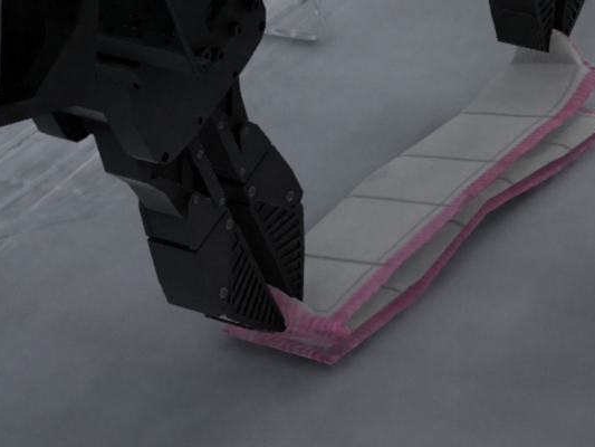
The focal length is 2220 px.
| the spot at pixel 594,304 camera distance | 92.4cm |
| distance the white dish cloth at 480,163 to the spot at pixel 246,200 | 16.0cm |
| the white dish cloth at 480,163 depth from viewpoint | 99.6cm |
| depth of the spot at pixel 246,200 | 87.4cm |
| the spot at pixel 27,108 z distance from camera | 67.8cm |
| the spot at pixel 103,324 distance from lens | 96.8cm |
